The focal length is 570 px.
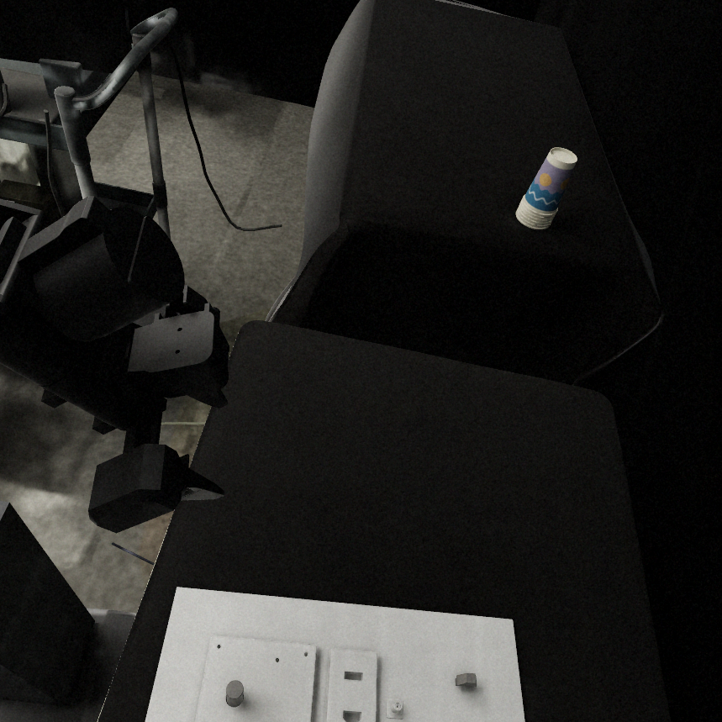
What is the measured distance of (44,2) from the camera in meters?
0.989

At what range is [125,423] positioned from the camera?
0.392 meters

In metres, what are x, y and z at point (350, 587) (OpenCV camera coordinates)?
(-0.013, 0.262, 0.648)

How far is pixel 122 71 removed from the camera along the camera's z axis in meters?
0.956

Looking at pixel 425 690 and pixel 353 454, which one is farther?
pixel 353 454

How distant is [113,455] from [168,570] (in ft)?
3.426

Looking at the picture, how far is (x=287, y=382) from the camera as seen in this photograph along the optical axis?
82.2cm

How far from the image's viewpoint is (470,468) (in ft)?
2.558

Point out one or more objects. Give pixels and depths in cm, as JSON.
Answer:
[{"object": "cart", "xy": [76, 127], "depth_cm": 98.9}, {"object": "paper cups", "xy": [536, 208], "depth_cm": 114.1}]

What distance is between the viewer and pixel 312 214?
4.175 feet

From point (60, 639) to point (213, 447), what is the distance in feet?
1.465

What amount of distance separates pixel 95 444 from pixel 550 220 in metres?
1.299

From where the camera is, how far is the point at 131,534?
1430mm

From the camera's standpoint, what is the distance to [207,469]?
0.713 meters

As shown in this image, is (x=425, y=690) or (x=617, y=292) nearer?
(x=425, y=690)

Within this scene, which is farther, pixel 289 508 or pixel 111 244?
pixel 289 508

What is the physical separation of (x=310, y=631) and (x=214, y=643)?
0.101 m

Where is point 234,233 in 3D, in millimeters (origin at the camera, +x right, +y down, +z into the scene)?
(-492, -496, 2240)
